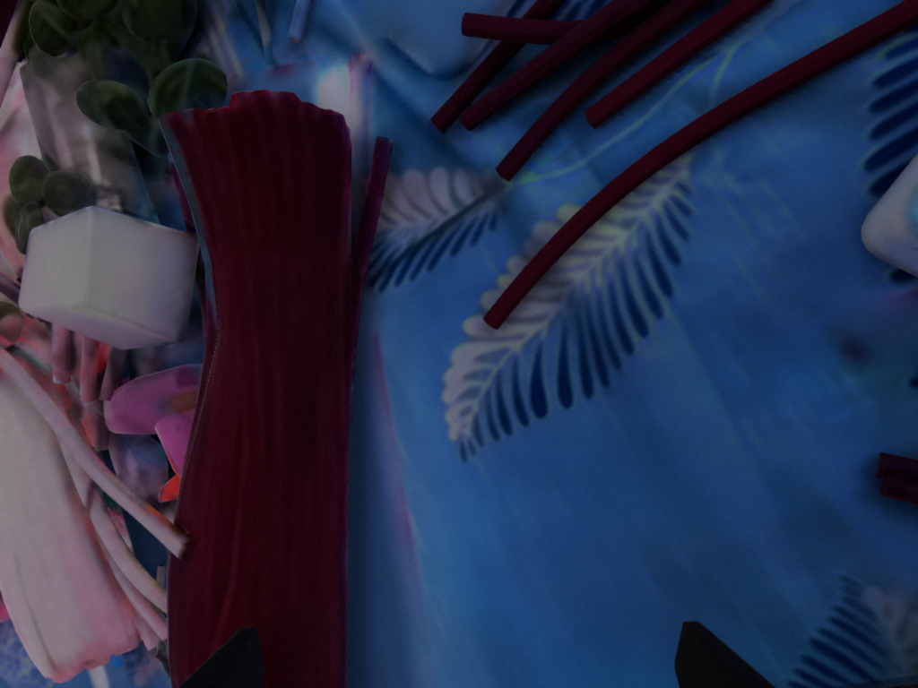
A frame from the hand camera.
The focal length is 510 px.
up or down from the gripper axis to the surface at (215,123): Up.
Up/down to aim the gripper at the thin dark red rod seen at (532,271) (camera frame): Up.
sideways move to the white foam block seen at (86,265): 6 in left.
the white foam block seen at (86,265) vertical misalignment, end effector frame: 2 in up.
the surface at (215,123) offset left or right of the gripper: 4 in left.
